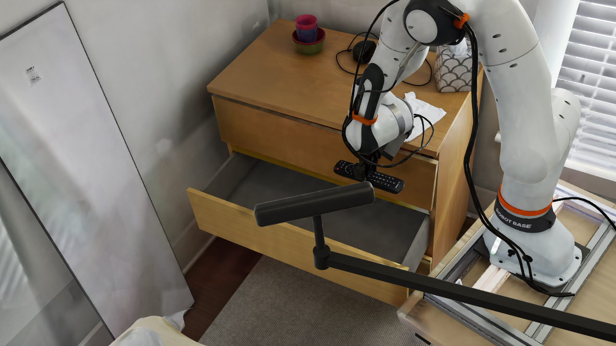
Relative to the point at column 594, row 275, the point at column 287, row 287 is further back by 3.0ft.
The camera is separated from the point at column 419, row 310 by 4.4ft.
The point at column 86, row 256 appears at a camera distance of 5.7ft.
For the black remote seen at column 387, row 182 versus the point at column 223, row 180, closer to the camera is the black remote seen at column 387, row 182.
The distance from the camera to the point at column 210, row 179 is 6.9ft.
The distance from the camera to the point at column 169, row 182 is 7.0ft.
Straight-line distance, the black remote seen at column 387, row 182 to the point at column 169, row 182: 2.8ft.
